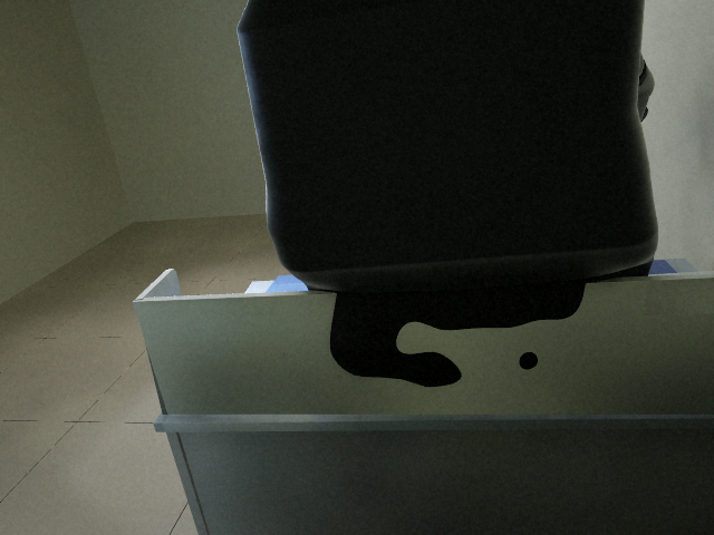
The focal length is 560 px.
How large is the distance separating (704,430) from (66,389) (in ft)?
7.345

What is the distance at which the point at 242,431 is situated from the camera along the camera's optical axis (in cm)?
72.3

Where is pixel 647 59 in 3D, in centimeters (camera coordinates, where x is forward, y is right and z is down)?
(130.0, 68.1, -48.7)

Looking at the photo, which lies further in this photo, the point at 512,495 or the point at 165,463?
the point at 165,463

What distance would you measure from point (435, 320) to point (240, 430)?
11.63 inches

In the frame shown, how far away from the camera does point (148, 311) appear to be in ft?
2.206

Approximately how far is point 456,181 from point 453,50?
10.5 centimetres

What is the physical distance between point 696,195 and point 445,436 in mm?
735

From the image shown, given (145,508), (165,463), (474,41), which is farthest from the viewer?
(165,463)

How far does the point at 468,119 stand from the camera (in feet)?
1.501

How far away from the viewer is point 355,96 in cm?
46.4

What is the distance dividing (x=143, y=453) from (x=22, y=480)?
0.369 metres

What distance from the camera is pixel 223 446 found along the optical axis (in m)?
0.737

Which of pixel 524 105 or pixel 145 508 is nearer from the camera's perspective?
pixel 524 105

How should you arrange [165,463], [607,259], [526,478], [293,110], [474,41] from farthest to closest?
[165,463], [526,478], [607,259], [293,110], [474,41]

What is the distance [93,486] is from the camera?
1.684 metres

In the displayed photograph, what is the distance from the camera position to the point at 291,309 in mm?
641

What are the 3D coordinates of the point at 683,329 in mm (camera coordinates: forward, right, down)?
(578, 340, 64)

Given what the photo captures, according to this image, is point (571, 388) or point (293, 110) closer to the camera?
point (293, 110)

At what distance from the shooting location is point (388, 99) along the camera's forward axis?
1.513ft

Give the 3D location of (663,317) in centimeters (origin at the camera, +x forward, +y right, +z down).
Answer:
(57.6, 31.8, 5.2)

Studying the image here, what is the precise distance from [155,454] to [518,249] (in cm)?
163.7

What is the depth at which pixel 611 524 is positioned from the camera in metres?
0.702
